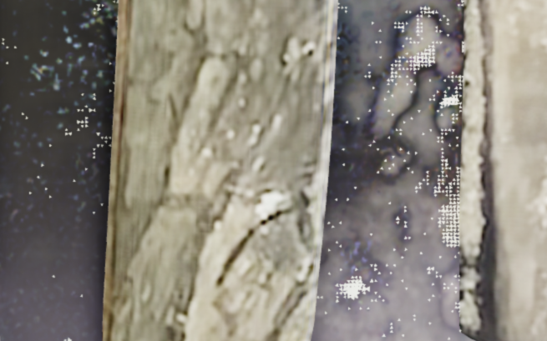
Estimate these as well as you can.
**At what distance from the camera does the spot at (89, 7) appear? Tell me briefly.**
Approximately 0.347 metres.

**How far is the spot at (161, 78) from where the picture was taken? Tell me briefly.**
Roughly 0.322 metres from the viewpoint.

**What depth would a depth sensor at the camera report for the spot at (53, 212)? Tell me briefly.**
Maybe 0.343 metres.

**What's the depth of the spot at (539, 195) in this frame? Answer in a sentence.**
I'd estimate 0.371 metres.

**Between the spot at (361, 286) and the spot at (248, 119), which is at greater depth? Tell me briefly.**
Probably the spot at (361, 286).

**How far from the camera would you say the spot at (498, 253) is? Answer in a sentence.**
It's about 0.369 metres away.

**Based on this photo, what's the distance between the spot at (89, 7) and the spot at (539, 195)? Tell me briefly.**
About 0.273 metres, straight-line.

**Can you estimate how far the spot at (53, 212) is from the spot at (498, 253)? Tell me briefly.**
About 0.250 metres.

